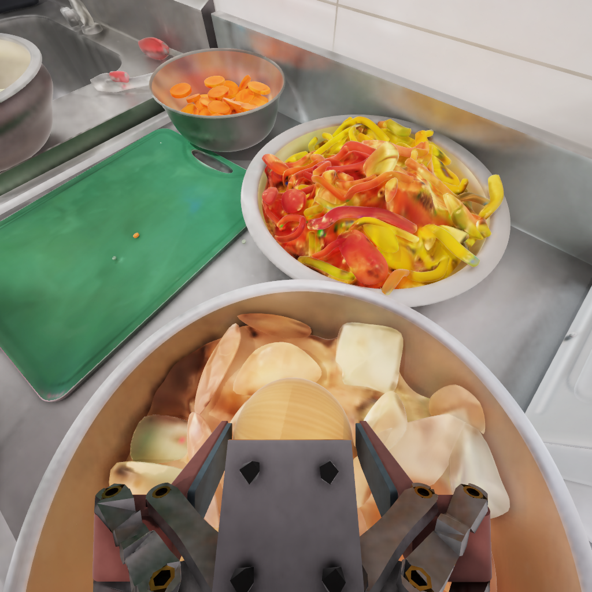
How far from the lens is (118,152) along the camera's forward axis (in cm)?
46.8

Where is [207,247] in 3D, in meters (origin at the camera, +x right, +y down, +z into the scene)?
(-0.132, -0.072, 0.371)

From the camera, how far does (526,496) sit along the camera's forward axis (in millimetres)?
160

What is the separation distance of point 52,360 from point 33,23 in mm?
1108

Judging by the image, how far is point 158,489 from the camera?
0.093 metres

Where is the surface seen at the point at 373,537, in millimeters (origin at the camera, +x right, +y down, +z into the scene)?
(23, 72, 74)

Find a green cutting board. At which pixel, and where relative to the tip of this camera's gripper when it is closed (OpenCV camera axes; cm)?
(45, 311), offset (-32.4, -7.0, 15.2)

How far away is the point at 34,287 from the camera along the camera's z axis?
1.117 ft

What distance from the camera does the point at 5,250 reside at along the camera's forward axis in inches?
14.47

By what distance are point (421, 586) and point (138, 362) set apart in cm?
18.6

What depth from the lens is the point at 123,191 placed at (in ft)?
1.386

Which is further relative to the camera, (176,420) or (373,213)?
(373,213)

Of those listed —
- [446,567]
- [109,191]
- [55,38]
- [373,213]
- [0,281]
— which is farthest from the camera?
[55,38]

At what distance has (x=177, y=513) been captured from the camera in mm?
83

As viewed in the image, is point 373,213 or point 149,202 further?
point 149,202

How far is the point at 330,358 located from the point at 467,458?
0.391 feet

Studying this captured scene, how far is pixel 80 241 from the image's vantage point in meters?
0.375

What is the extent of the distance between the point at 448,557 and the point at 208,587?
6.5cm
